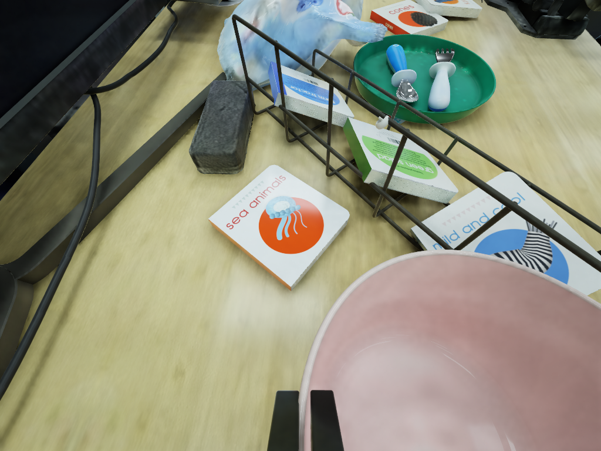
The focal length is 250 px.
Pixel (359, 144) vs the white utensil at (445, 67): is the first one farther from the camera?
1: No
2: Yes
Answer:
1
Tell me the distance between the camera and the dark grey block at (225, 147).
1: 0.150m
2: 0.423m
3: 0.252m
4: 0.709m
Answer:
3
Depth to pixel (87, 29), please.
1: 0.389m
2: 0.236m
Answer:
2
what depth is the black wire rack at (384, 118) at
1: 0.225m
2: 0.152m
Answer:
2
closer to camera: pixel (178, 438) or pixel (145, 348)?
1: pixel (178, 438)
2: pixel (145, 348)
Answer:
1
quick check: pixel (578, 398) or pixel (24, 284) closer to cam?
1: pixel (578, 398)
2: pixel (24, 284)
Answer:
1
